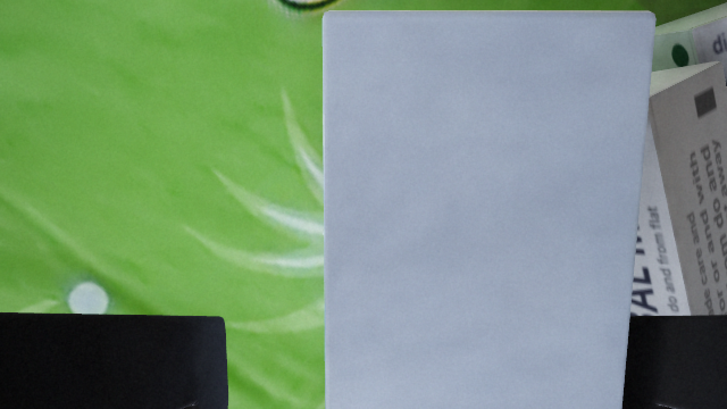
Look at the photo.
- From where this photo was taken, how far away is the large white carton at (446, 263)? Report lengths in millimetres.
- 68 mm
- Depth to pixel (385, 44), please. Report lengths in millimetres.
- 63 mm
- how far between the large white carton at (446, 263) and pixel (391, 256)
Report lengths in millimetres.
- 6 mm
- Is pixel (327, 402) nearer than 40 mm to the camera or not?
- no
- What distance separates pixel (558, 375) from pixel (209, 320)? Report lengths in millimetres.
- 41 mm
